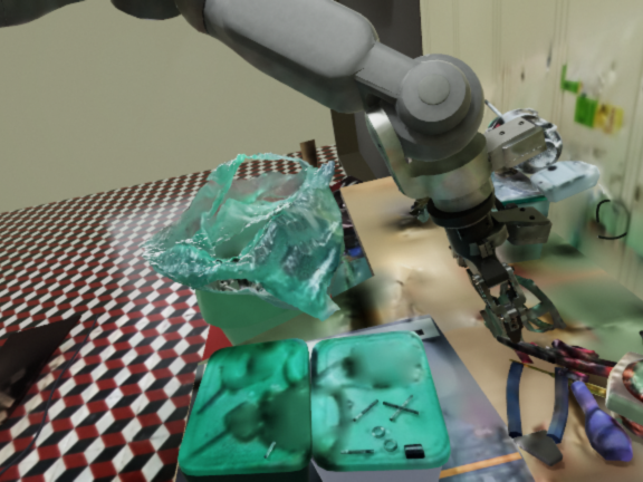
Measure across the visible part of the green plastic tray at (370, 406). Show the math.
Actual size ~ 13.4 cm
Edges: (311, 407), (439, 405)
Size in the image = sqrt((439 - 311)**2 + (407 - 405)**2) = 128 px
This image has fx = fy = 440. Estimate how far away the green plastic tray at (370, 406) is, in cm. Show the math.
Distance = focal length * actual size / size in the image = 440 * 13.4 / 128 = 46.1 cm
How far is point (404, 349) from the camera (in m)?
0.53
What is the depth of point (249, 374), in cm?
52.8
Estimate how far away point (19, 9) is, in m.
0.41
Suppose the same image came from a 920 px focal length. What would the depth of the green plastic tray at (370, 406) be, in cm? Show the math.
Distance = focal length * actual size / size in the image = 920 * 13.4 / 128 = 96.3 cm
